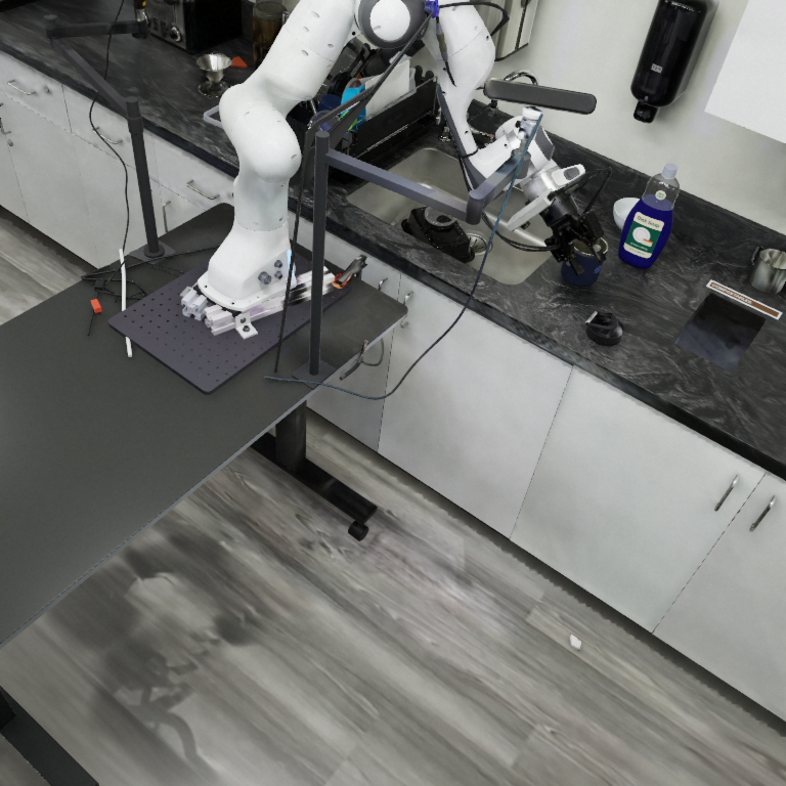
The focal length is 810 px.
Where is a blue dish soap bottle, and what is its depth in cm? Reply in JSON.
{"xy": [643, 232], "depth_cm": 192.9}
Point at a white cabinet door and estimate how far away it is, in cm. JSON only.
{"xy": [460, 398], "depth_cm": 211.3}
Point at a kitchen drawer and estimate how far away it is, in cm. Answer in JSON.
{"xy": [37, 87], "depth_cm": 252.1}
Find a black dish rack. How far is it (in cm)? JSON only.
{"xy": [418, 103], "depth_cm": 221.3}
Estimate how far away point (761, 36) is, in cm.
146.7
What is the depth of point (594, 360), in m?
1.754
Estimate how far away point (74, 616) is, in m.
2.162
